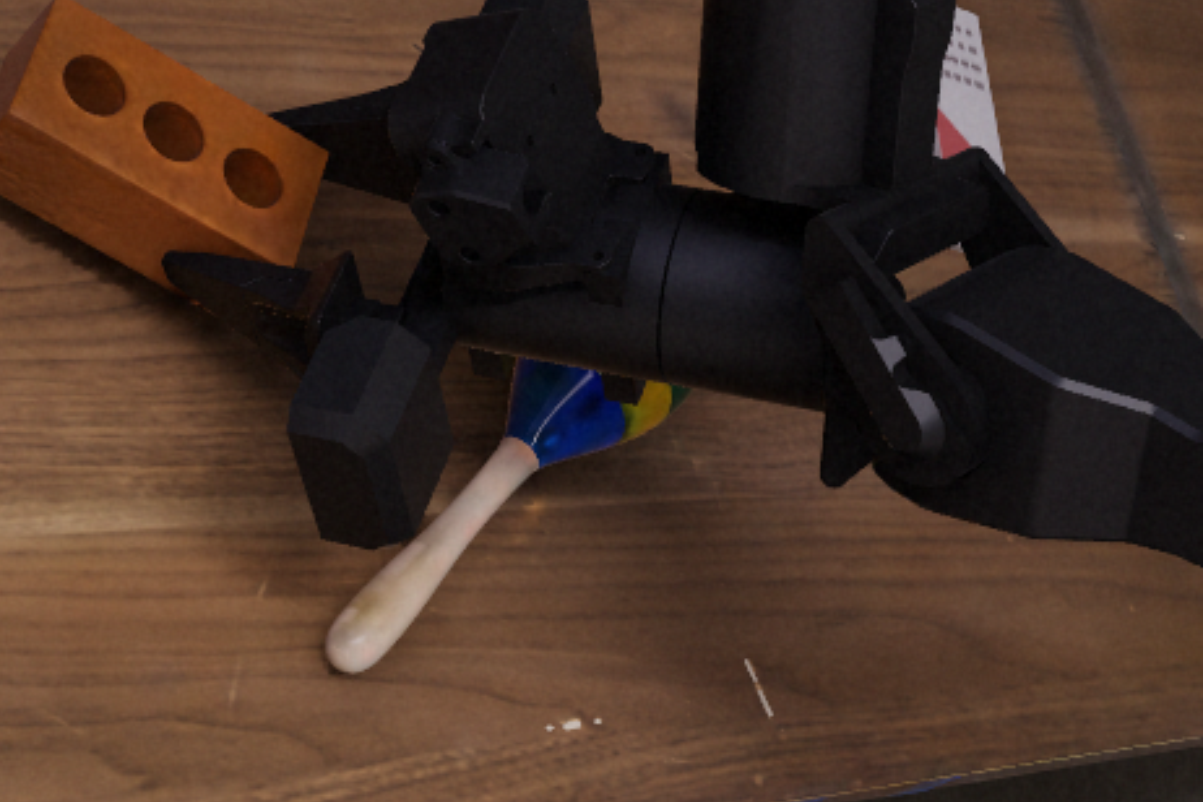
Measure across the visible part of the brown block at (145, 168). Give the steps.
True size ≈ 6.1 cm
Opposite edges: (100, 249), (197, 76)
Size in pixels = √((197 − 100)² + (249 − 76)²) = 198 px
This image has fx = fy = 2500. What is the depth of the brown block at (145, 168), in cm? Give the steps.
Depth = focal length × true size ÷ size in pixels = 2500 × 6.1 ÷ 198 = 77.0 cm
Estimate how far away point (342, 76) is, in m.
0.87
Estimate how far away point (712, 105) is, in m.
0.67
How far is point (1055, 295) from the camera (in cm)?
64.7
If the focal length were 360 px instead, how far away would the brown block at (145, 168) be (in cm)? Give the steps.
Depth = focal length × true size ÷ size in pixels = 360 × 6.1 ÷ 198 = 11.1 cm
